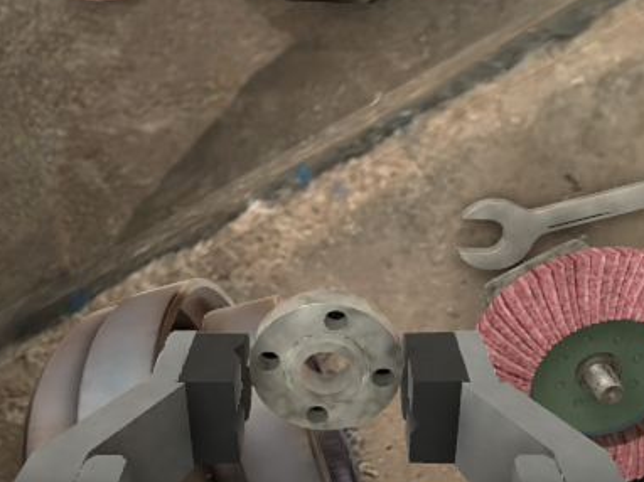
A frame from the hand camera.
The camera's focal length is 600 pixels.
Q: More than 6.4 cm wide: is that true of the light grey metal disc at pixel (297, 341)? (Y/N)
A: N
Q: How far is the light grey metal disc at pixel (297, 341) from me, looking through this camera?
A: 11.5 cm
